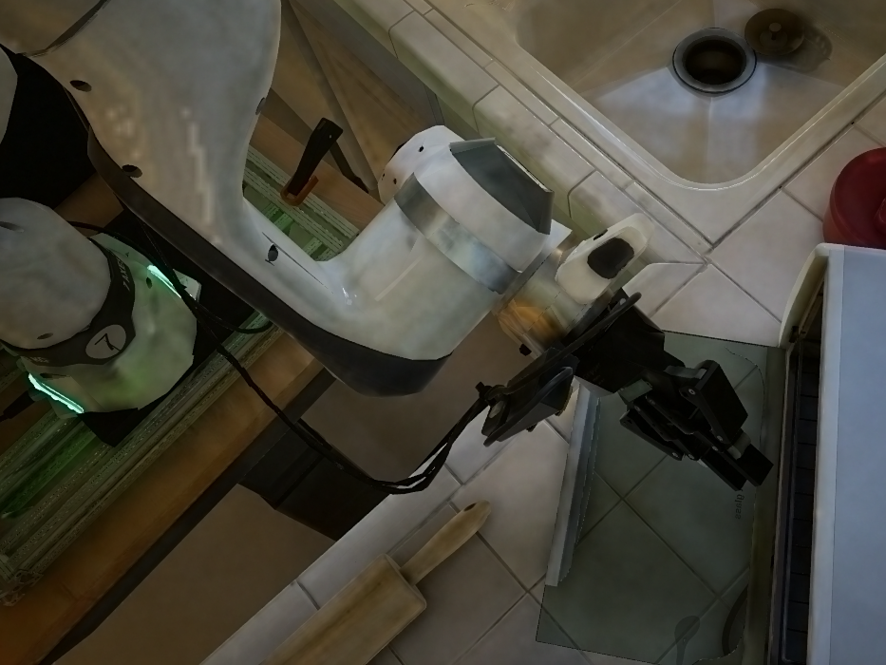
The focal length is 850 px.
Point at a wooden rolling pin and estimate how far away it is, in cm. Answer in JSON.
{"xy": [380, 600], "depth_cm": 66.6}
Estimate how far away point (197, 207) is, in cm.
41.6
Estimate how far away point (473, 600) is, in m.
0.714
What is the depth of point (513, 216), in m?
0.515
